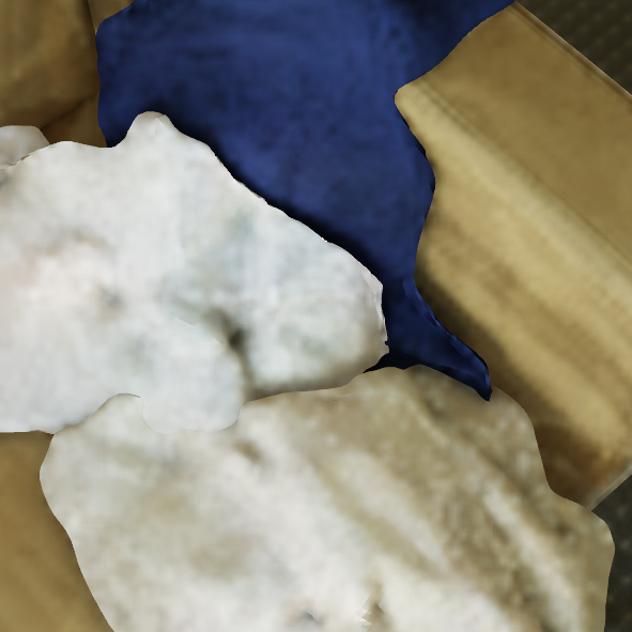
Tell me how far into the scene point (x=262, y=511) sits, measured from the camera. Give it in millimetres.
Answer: The camera is 774 mm from point (x=262, y=511).
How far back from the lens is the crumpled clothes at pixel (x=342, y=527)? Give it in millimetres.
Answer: It's 749 mm away.
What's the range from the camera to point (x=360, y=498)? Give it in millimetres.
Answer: Depth: 763 mm.
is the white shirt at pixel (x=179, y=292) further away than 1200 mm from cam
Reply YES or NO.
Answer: NO
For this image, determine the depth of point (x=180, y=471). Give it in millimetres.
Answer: I'd estimate 811 mm.
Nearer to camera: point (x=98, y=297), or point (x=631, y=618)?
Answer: It's point (x=98, y=297).
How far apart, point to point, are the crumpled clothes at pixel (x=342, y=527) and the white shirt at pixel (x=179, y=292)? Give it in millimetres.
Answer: I get 172 mm.
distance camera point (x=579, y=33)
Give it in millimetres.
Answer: Roughly 1674 mm.
